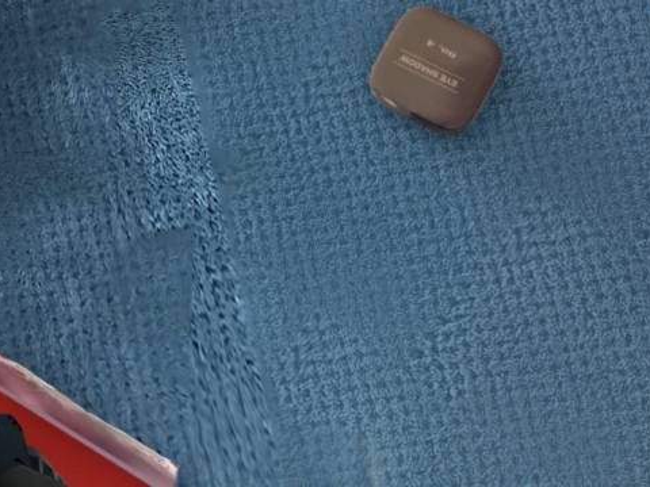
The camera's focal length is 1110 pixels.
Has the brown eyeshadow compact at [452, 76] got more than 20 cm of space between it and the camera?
yes

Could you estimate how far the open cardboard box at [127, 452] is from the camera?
In this image, the depth of the open cardboard box at [127, 452] is roughly 48.8 cm.

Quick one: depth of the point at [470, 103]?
The scene depth at the point at [470, 103] is 51.1 cm.

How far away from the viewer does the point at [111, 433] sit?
The camera is separated from the point at [111, 433] by 48.3 cm.

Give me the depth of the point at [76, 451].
From the lens, the point at [76, 451] is about 51.7 cm away.

